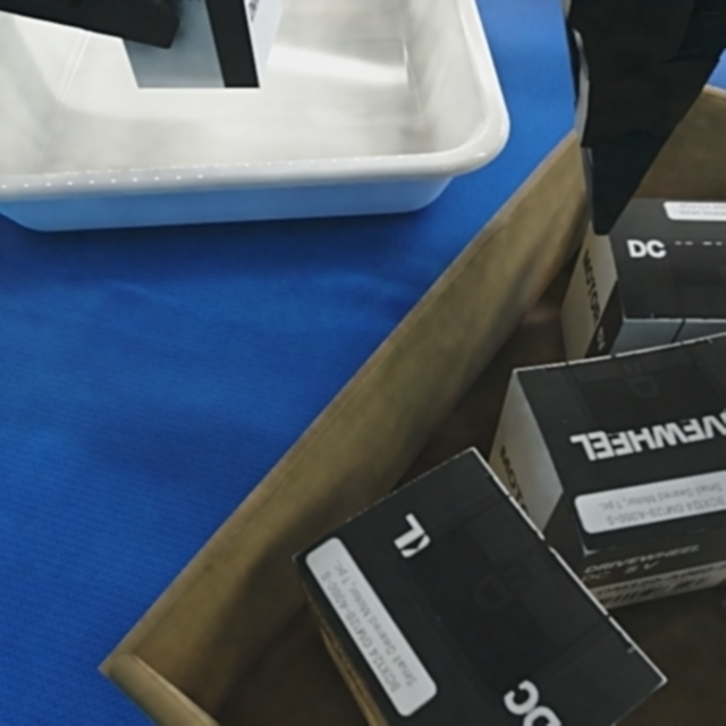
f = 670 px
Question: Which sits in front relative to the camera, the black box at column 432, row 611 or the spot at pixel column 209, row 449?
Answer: black box at column 432, row 611

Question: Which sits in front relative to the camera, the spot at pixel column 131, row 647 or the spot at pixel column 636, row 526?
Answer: spot at pixel column 131, row 647

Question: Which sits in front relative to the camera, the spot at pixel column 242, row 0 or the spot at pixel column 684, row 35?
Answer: spot at pixel column 684, row 35

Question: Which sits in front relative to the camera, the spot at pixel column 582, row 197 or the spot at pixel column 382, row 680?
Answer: spot at pixel column 382, row 680

